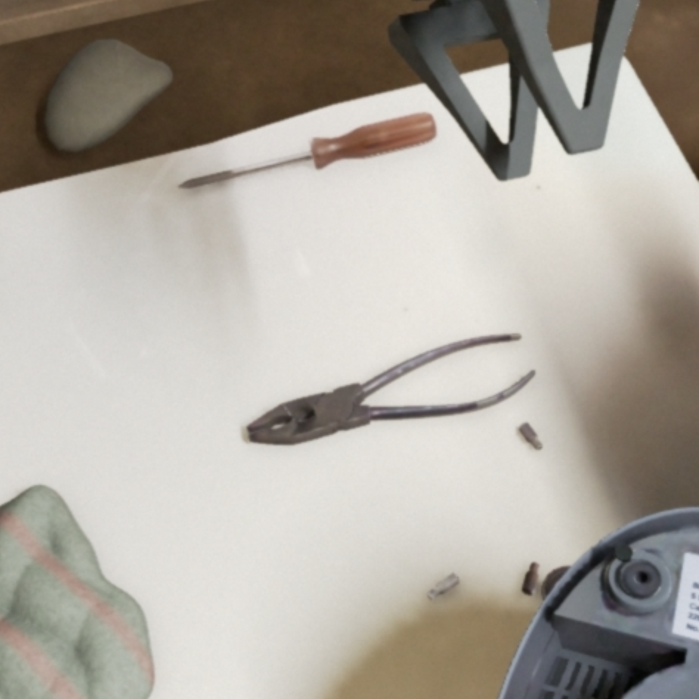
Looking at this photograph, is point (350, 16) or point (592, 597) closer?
point (592, 597)

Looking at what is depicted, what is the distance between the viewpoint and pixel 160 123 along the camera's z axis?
2.03m

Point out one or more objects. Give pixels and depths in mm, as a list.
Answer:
- brown handled screwdriver [415, 136]: 738 mm
- grey pliers [319, 418]: 616 mm
- crumpled striped cloth [64, 662]: 535 mm

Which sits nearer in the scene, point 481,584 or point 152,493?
point 481,584

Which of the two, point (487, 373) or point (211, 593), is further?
point (487, 373)

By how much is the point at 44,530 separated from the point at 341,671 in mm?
188

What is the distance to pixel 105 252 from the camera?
2.374ft

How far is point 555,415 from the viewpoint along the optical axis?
2.020ft

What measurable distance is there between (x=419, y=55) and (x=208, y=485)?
0.30 metres

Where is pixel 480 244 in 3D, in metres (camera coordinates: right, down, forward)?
(0.088, -0.071, 0.697)

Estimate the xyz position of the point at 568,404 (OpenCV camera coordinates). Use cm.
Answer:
(13.2, 3.3, 61.9)

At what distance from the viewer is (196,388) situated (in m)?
0.65

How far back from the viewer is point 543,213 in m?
0.71

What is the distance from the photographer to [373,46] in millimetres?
2104

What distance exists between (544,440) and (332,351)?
5.76 inches

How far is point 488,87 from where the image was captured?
2.566 ft

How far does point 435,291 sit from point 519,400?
0.10 meters

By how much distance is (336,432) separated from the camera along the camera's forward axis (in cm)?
62.2
